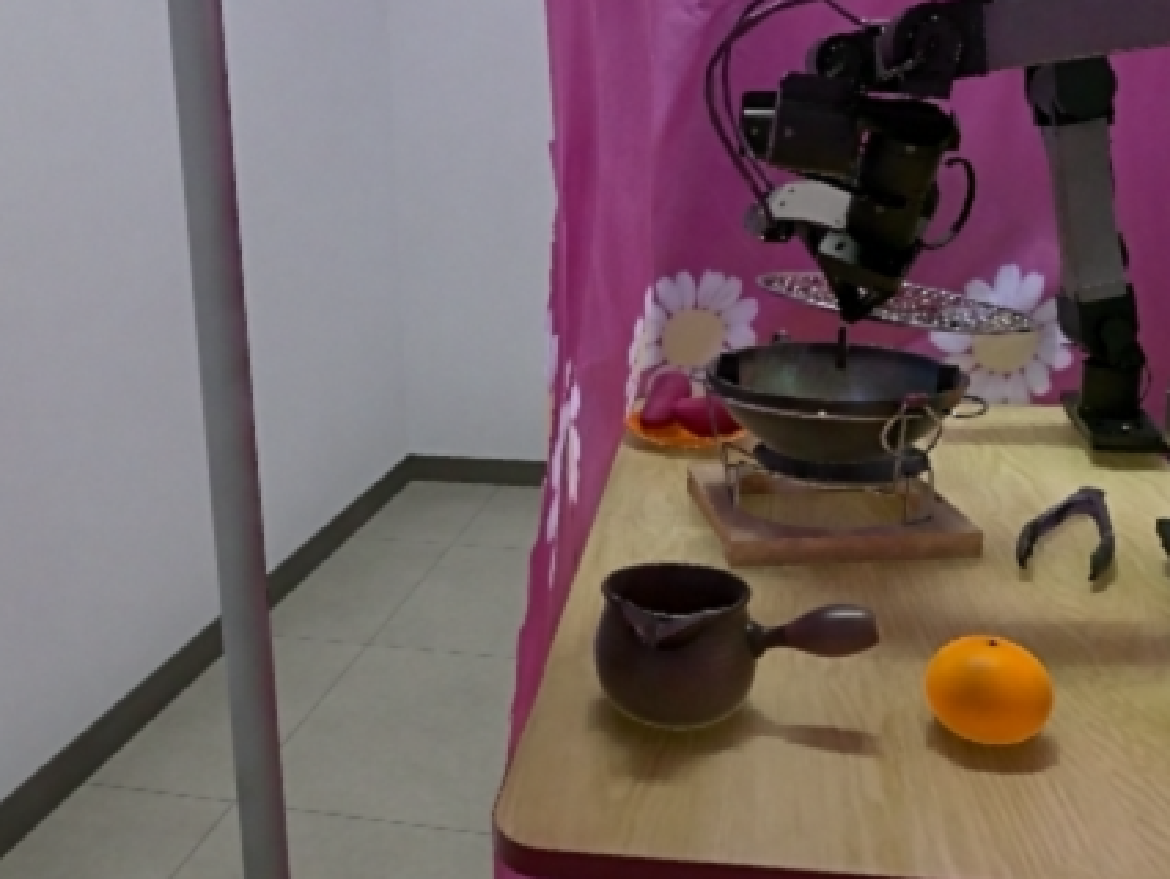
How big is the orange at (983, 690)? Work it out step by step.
Real size ≈ 7.5 cm
Edges: (926, 690), (1053, 690)
Size in the image = 1053 - 926 = 127 px
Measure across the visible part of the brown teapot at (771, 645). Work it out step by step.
Real size ≈ 17.9 cm
Edges: (593, 645), (878, 645)
Size in the image = 878 - 593 = 285 px
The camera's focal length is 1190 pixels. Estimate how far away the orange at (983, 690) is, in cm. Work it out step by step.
Depth = focal length * real size / size in the image = 1190 * 7.5 / 127 = 70.3 cm
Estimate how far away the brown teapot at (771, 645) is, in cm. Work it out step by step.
Depth = focal length * real size / size in the image = 1190 * 17.9 / 285 = 74.7 cm
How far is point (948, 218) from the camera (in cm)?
151.1
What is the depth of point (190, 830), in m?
1.916
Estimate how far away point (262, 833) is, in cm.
56.8
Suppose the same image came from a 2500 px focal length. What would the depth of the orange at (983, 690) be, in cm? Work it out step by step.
Depth = focal length * real size / size in the image = 2500 * 7.5 / 127 = 147.6 cm
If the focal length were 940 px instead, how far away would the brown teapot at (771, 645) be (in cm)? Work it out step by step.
Depth = focal length * real size / size in the image = 940 * 17.9 / 285 = 59.0 cm
